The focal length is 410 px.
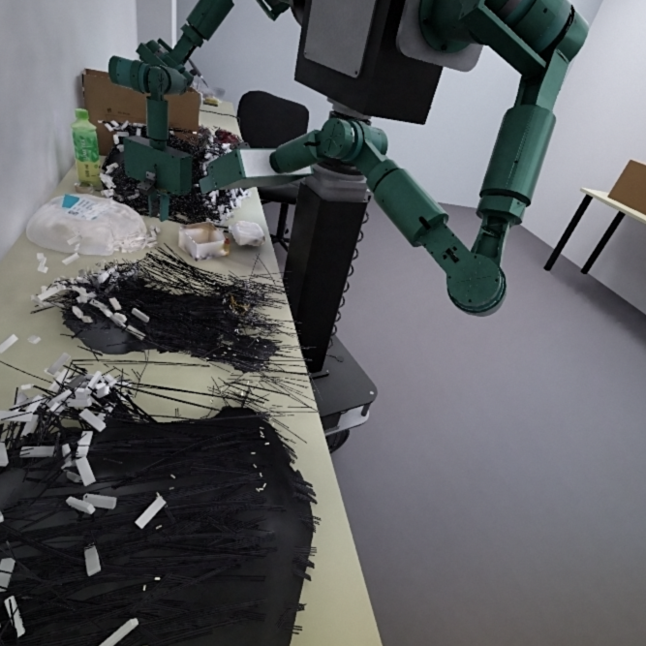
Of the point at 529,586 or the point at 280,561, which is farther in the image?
the point at 529,586

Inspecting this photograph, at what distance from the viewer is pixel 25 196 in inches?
39.77

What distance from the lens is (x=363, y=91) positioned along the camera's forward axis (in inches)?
29.94

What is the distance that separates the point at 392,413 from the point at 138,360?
1283 mm

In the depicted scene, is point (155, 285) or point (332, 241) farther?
point (332, 241)

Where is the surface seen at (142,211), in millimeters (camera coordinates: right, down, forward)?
(-512, -320, 1183)

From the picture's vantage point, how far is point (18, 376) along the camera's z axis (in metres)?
0.671

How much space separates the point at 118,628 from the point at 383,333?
1.980 metres

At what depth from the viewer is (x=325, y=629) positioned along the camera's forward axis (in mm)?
475

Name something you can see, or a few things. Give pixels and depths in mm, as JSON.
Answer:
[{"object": "green drink bottle", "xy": [89, 138], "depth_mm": 1194}, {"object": "small open box", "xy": [200, 239], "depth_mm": 1136}]

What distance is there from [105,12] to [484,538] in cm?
257.2

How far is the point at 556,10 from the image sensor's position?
0.461m

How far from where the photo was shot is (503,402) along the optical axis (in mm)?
2017

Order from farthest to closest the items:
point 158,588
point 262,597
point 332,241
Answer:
point 332,241, point 262,597, point 158,588

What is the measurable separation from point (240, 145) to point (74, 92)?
1.035 meters

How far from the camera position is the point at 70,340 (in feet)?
2.473

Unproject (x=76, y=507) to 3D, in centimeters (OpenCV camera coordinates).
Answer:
(-25.3, 19.0, 43.9)

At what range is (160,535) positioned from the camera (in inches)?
17.74
